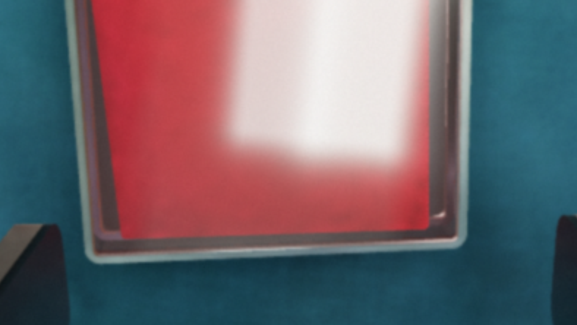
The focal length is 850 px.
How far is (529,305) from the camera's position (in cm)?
19.5

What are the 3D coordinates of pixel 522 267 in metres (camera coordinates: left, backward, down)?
(-0.053, -0.192, 0.024)

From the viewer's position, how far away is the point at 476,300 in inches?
7.67

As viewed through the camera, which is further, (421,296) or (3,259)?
(421,296)

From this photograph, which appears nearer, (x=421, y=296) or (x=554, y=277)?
(x=554, y=277)

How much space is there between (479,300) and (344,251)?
39mm

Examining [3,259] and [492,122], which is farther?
[492,122]

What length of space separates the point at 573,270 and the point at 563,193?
0.053 meters

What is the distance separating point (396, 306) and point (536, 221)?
0.037 m

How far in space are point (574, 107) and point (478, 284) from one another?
0.148 feet

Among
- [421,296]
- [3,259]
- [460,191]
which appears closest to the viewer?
[3,259]

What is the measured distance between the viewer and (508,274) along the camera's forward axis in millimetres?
193

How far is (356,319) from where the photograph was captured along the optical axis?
7.73 inches

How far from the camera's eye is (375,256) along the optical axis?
19.1 centimetres

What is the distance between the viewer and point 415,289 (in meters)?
0.194

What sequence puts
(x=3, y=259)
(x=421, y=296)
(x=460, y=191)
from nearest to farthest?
(x=3, y=259) → (x=460, y=191) → (x=421, y=296)

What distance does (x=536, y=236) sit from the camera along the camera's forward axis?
0.190m

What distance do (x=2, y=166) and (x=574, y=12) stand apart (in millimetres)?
126

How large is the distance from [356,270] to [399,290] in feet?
0.036

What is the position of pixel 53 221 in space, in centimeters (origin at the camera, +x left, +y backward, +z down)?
(5.3, -18.9, 1.3)

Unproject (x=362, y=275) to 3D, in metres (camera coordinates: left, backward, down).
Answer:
(-0.017, -0.193, 0.026)

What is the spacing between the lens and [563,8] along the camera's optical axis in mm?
174

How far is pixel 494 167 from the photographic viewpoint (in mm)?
185
